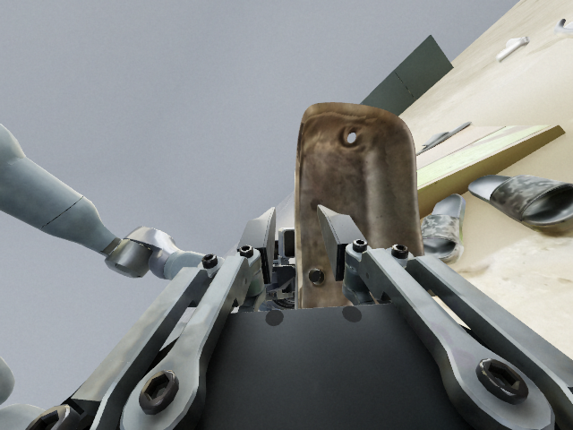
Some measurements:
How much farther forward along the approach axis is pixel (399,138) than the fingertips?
Pixel (399,138): 5.5 cm.
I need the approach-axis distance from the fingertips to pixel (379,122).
5.8 cm or so.
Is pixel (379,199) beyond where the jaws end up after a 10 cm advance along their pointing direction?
No.
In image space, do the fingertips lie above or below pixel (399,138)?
In the photo, the fingertips are below pixel (399,138).
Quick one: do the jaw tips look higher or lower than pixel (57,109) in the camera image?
The jaw tips are lower in the camera image.
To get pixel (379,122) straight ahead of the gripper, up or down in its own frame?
Go up.
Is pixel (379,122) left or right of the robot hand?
I'd say right.
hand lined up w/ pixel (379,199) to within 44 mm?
No.
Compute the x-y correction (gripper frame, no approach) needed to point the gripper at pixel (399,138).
You'd move 9.2 cm to the right and 4.4 cm up.
